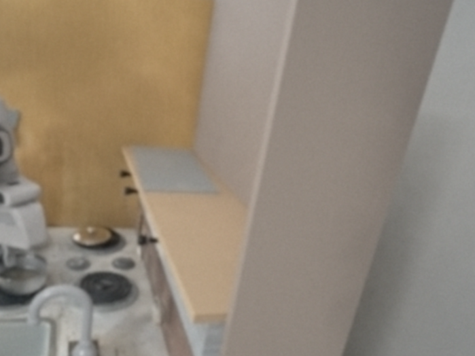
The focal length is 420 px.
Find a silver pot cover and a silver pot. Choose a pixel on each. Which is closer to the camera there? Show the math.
Silver pot cover: at (94, 238), depth ≈ 93.0 cm
Silver pot: at (30, 263), depth ≈ 77.7 cm
Depths: 77.7 < 93.0
Answer: silver pot
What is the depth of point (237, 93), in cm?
77.3
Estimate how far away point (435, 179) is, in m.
1.026
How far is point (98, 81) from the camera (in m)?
0.915
